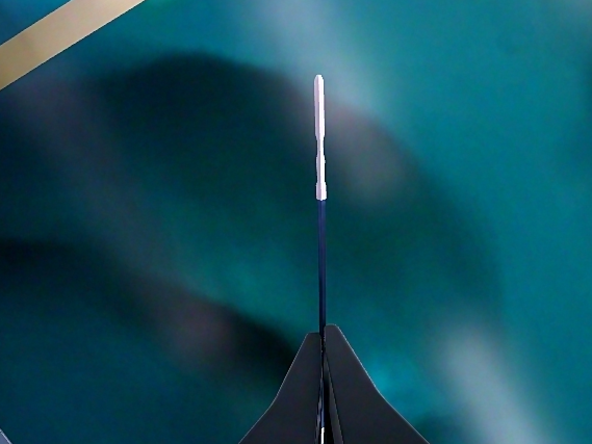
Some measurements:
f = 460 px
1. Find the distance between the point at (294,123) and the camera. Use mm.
Around 143 millimetres
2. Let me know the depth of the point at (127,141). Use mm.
Around 148 millimetres
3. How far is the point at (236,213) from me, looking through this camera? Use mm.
Around 152 millimetres
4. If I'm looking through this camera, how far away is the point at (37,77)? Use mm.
Around 145 millimetres
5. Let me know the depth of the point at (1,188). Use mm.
Around 155 millimetres
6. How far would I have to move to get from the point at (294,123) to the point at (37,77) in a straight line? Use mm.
Around 81 millimetres
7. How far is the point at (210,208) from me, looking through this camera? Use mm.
Around 152 millimetres
